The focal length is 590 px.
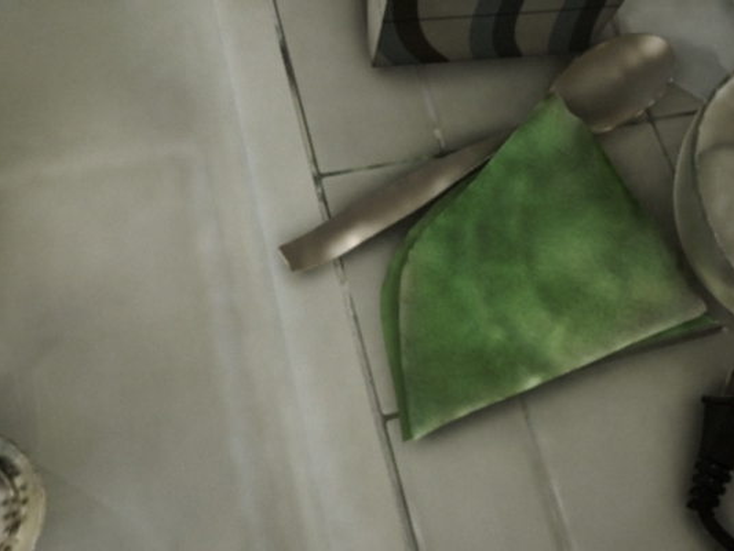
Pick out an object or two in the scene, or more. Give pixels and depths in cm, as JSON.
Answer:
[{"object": "black power cord", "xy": [725, 446], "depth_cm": 23.2}, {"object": "green cloth", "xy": [466, 317], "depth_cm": 24.3}, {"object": "metal spoon", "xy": [599, 91], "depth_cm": 28.6}]

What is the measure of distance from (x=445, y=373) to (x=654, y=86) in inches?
6.81

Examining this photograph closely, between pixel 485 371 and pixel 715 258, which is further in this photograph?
pixel 485 371

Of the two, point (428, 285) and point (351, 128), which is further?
point (351, 128)

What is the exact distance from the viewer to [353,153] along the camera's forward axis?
0.27 m

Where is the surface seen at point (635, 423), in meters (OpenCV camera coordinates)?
(0.115, 0.063, 0.248)

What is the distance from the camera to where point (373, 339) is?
9.70 inches

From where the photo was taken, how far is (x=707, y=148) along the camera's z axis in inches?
10.34

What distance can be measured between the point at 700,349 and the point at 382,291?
147mm

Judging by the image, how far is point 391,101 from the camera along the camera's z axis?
0.28 meters

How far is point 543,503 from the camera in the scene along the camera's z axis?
235 mm

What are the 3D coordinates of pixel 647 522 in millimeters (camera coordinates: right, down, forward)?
(115, 101, 237)

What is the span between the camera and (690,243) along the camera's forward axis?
226 mm

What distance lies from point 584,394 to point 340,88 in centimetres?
17.6

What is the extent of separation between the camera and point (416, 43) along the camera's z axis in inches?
10.60

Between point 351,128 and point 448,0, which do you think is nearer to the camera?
point 448,0

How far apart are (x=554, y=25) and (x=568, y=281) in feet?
0.41

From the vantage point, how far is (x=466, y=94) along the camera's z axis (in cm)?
28.5
